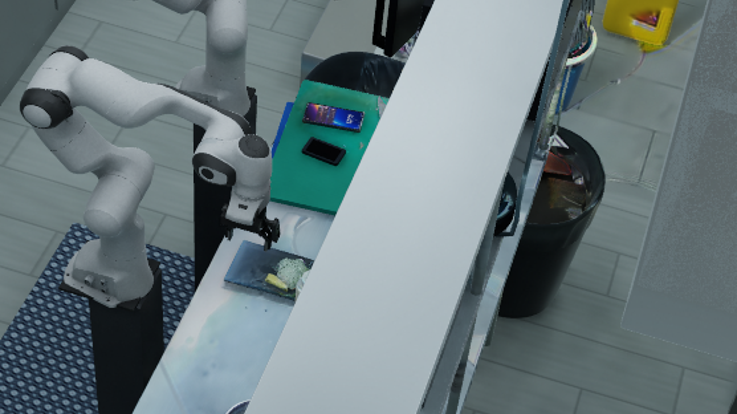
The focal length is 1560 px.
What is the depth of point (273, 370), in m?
2.647
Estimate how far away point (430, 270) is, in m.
2.832
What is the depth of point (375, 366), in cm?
267.4
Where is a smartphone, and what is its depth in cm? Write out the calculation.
Pixel: (347, 116)
Opposite edges: (305, 112), (363, 122)
Size in pixels = sqrt((363 - 305)^2 + (122 - 112)^2) = 59 px
True size ≈ 16.7 cm
Depth = focal length * true size / size in pixels = 1560 * 16.7 / 59 = 441.6 cm
